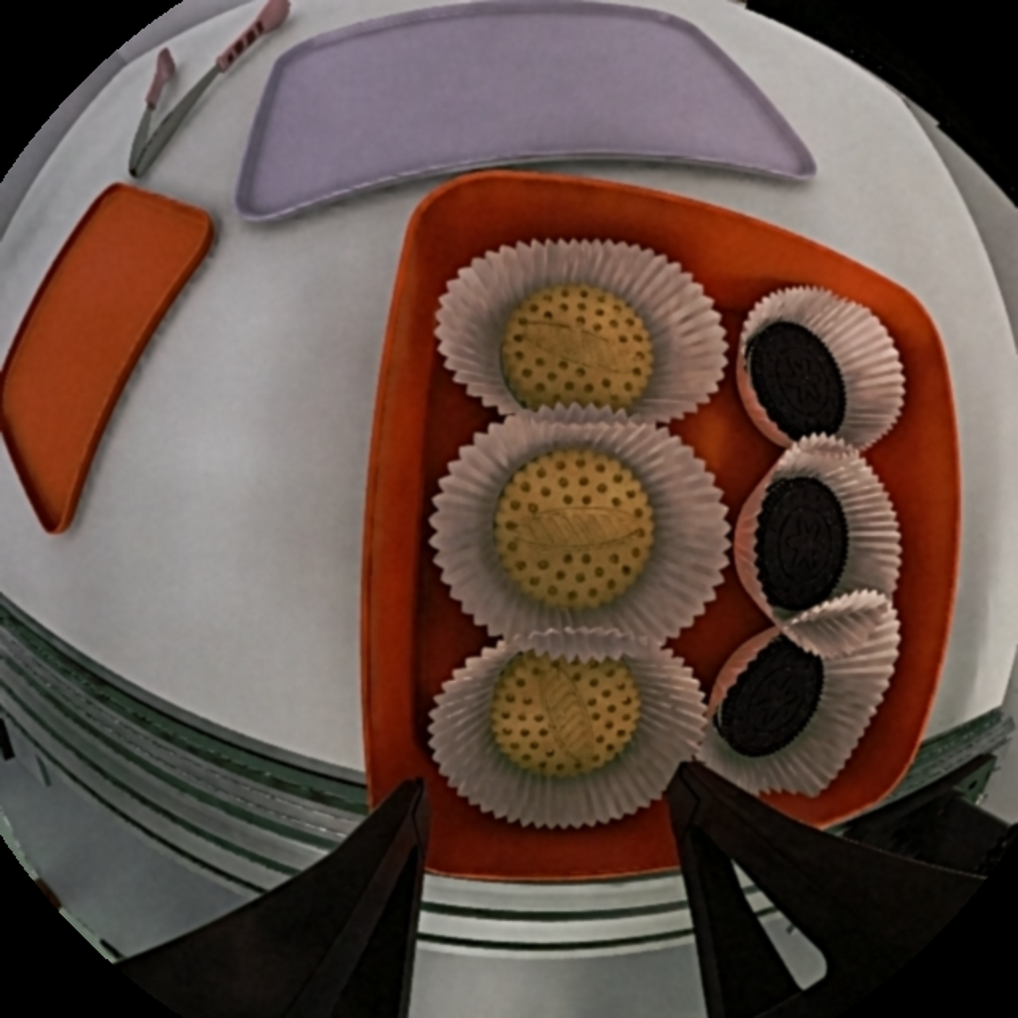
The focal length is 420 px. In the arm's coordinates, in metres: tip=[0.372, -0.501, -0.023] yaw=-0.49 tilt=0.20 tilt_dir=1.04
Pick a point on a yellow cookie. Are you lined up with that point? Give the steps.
Yellow cookie: pixel (589, 559)
Going straight down, the gripper lands at: (538, 715)
Error right in the picture ≈ 0.015 m
Error up in the picture ≈ 0.051 m
Picture right, in the arm's axes = (cos(yaw), sin(yaw)) = (cos(-0.49), sin(-0.49)) = (0.882, -0.471)
Picture up, in the arm's axes = (-sin(yaw), cos(yaw)) = (0.471, 0.882)
Move = error right · picture right + error up · picture up = 0.015 · (0.882, -0.471) + 0.051 · (0.471, 0.882) = (0.037, 0.038) m
Target = tip + move = (0.372, -0.501) + (0.037, 0.038) = (0.409, -0.463) m
Distance to move = √(0.037² + 0.038²) = 0.053 m
Lined up (within 0.02 m)? 0.053 ≥ 0.02, so no
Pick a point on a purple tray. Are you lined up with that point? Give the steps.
Purple tray: pixel (458, 80)
Going straight down, the gripper lands at: (538, 715)
Error right in the picture ≈ -0.037 m
Error up in the picture ≈ 0.299 m
Picture right, in the arm's axes = (cos(yaw), sin(yaw)) = (cos(-0.49), sin(-0.49)) = (0.882, -0.471)
Picture up, in the arm's axes = (-sin(yaw), cos(yaw)) = (0.471, 0.882)
Move = error right · picture right + error up · picture up = -0.037 · (0.882, -0.471) + 0.299 · (0.471, 0.882) = (0.108, 0.281) m
Target = tip + move = (0.372, -0.501) + (0.108, 0.281) = (0.480, -0.220) m
Distance to move = √(0.108² + 0.281²) = 0.301 m
Lined up (within 0.02 m)? 0.301 ≥ 0.02, so no
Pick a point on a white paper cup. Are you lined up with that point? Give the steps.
White paper cup: pixel (691, 330)
Going straight down, the gripper lands at: (538, 715)
Error right in the picture ≈ 0.047 m
Error up in the picture ≈ 0.122 m
Picture right, in the arm's axes = (cos(yaw), sin(yaw)) = (cos(-0.49), sin(-0.49)) = (0.882, -0.471)
Picture up, in the arm's axes = (-sin(yaw), cos(yaw)) = (0.471, 0.882)
Move = error right · picture right + error up · picture up = 0.047 · (0.882, -0.471) + 0.122 · (0.471, 0.882) = (0.099, 0.085) m
Target = tip + move = (0.372, -0.501) + (0.099, 0.085) = (0.471, -0.416) m
Distance to move = √(0.099² + 0.085²) = 0.130 m
Lined up (within 0.02 m)? 0.130 ≥ 0.02, so no
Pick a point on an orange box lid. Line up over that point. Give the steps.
Orange box lid: pixel (54, 380)
Going straight down, the gripper lands at: (538, 715)
Error right in the picture ≈ -0.286 m
Error up in the picture ≈ 0.143 m
Picture right, in the arm's axes = (cos(yaw), sin(yaw)) = (cos(-0.49), sin(-0.49)) = (0.882, -0.471)
Picture up, in the arm's axes = (-sin(yaw), cos(yaw)) = (0.471, 0.882)
Move = error right · picture right + error up · picture up = -0.286 · (0.882, -0.471) + 0.143 · (0.471, 0.882) = (-0.185, 0.261) m
Target = tip + move = (0.372, -0.501) + (-0.185, 0.261) = (0.187, -0.240) m
Distance to move = √((-0.185)² + 0.261²) = 0.320 m
Lined up before moving (within 0.02 m)? 0.320 ≥ 0.02, so no
